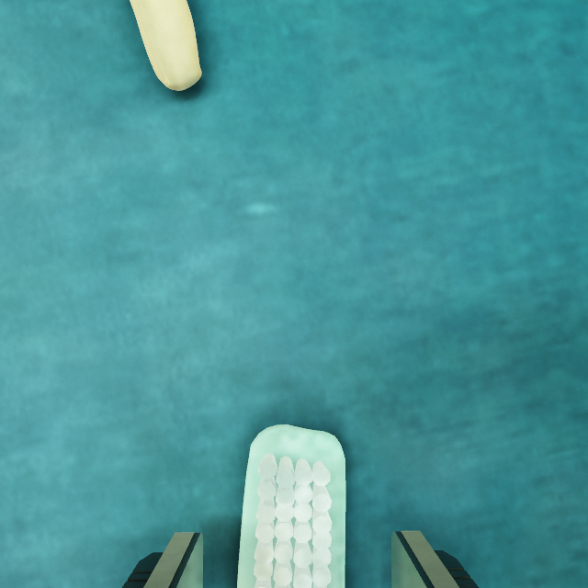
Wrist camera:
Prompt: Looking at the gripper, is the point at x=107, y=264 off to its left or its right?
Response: left

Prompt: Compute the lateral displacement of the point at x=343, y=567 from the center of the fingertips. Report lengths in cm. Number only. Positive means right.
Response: +1.3

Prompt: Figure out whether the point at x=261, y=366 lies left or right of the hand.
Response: left

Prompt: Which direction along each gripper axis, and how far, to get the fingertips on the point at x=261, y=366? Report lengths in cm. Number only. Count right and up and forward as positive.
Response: [-1.0, +5.2, +1.8]

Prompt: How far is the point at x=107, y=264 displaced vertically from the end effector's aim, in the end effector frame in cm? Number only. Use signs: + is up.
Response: +8.2

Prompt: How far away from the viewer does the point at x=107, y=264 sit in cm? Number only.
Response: 16.1

